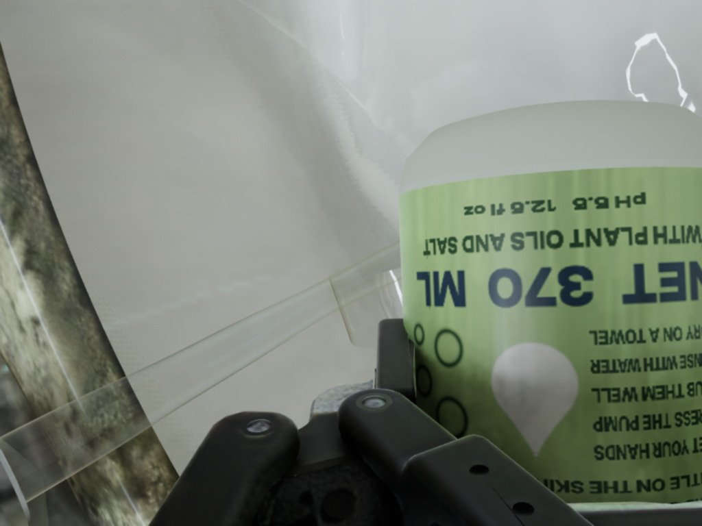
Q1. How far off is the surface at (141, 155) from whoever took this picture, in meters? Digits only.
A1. 0.273

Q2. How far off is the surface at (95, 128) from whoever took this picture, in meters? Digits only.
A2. 0.261

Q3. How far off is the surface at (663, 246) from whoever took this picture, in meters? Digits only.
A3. 0.123

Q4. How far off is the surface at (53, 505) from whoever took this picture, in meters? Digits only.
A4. 0.228

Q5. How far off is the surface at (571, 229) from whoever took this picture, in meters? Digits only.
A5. 0.123

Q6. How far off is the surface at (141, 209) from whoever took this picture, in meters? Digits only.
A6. 0.273

